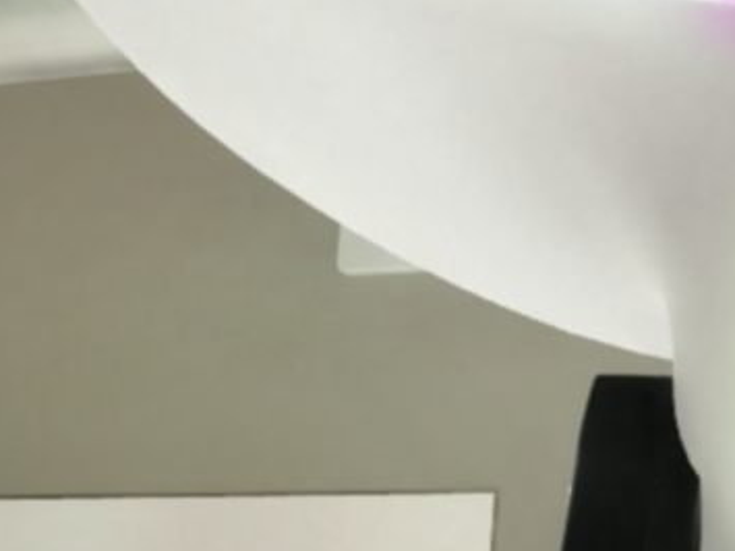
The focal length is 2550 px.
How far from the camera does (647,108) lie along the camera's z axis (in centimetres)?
14.3

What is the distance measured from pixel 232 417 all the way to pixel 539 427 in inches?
5.13

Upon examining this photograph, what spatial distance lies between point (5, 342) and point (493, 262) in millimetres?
904

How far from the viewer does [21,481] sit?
1.049 metres

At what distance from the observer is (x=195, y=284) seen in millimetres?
1042

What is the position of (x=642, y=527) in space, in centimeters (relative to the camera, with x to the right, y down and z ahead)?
(1.5, 1.4, 14.3)

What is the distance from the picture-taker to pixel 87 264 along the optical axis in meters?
1.067

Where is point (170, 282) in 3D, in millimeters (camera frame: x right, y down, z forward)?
(-79, 3, 1047)

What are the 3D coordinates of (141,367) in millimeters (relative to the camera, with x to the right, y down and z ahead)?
(-90, 37, 1041)

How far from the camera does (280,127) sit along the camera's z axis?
17.9 centimetres

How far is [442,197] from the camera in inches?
6.82

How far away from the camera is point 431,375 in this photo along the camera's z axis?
3.228ft

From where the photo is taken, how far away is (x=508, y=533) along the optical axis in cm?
95.1

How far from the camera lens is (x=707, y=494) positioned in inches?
5.74
